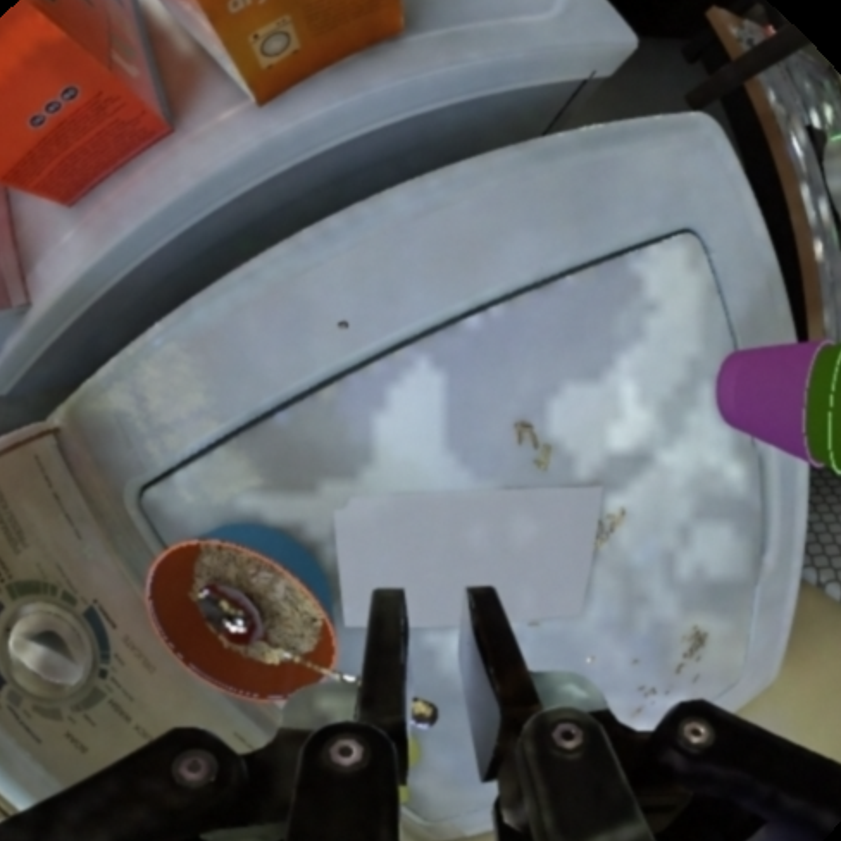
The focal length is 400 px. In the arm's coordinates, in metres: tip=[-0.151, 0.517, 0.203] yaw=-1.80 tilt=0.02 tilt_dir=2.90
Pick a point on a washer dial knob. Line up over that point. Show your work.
Washer dial knob: pixel (31, 660)
Going straight down, the gripper lands at: (408, 452)
Offset right in the image ≈ -0.205 m
Offset up in the image ≈ -0.084 m
Image right, in the arm's axes = (cos(yaw), sin(yaw)) = (cos(-1.80), sin(-1.80)) = (-0.227, -0.974)
Image up, in the arm's axes = (-sin(yaw), cos(yaw)) = (0.974, -0.227)
Move = offset right * image right + offset up * image up = -0.205 * (-0.227, -0.974) + (-0.084) * (0.974, -0.227) = (-0.035, 0.219) m
Goal = tip + move = (-0.151, 0.517) + (-0.035, 0.219) = (-0.186, 0.736) m
Distance to move = sqrt((-0.035)^2 + 0.219^2) = 0.222 m
Lined up already (within 0.02 m)? 0.222 >= 0.02, so no
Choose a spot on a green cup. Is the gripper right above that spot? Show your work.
Green cup: pixel (826, 445)
Going straight down, the gripper lands at: (408, 452)
Offset right in the image ≈ 0.221 m
Offset up in the image ≈ 0.030 m
Image right, in the arm's axes = (cos(yaw), sin(yaw)) = (cos(-1.80), sin(-1.80)) = (-0.227, -0.974)
Image up, in the arm's axes = (-sin(yaw), cos(yaw)) = (0.974, -0.227)
Move = offset right * image right + offset up * image up = 0.221 * (-0.227, -0.974) + 0.030 * (0.974, -0.227) = (-0.021, -0.222) m
Goal = tip + move = (-0.151, 0.517) + (-0.021, -0.222) = (-0.172, 0.295) m
Distance to move = sqrt((-0.021)^2 + (-0.222)^2) = 0.223 m
Lined up (within 0.02 m)? 0.223 >= 0.02, so no
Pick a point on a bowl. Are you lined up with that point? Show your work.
Bowl: pixel (276, 540)
Going straight down, the gripper lands at: (408, 452)
Offset right in the image ≈ -0.075 m
Offset up in the image ≈ -0.044 m
Image right, in the arm's axes = (cos(yaw), sin(yaw)) = (cos(-1.80), sin(-1.80)) = (-0.227, -0.974)
Image up, in the arm's axes = (-sin(yaw), cos(yaw)) = (0.974, -0.227)
Move = offset right * image right + offset up * image up = -0.075 * (-0.227, -0.974) + (-0.044) * (0.974, -0.227) = (-0.026, 0.083) m
Goal = tip + move = (-0.151, 0.517) + (-0.026, 0.083) = (-0.177, 0.600) m
Distance to move = sqrt((-0.026)^2 + 0.083^2) = 0.087 m
Lined up (within 0.02 m)? 0.087 >= 0.02, so no
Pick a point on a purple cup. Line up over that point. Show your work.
Purple cup: pixel (757, 376)
Going straight down, the gripper lands at: (408, 452)
Offset right in the image ≈ 0.215 m
Offset up in the image ≈ 0.058 m
Image right, in the arm's axes = (cos(yaw), sin(yaw)) = (cos(-1.80), sin(-1.80)) = (-0.227, -0.974)
Image up, in the arm's axes = (-sin(yaw), cos(yaw)) = (0.974, -0.227)
Move = offset right * image right + offset up * image up = 0.215 * (-0.227, -0.974) + 0.058 * (0.974, -0.227) = (0.008, -0.223) m
Goal = tip + move = (-0.151, 0.517) + (0.008, -0.223) = (-0.143, 0.294) m
Distance to move = sqrt(0.008^2 + (-0.223)^2) = 0.223 m
Lined up already (within 0.02 m)? 0.223 >= 0.02, so no
